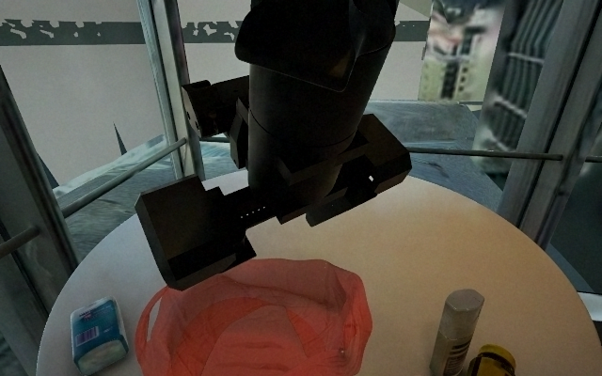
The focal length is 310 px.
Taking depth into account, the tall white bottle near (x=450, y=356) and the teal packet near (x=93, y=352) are 439 millimeters apart.
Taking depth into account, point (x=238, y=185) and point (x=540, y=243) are 1601 millimeters apart.
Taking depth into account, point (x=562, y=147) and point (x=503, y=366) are 1537 millimeters apart.
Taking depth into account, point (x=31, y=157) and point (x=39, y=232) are 236 millimeters apart.
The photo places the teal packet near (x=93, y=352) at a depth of 395 millimeters.
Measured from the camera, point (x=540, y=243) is 1608 millimeters away.
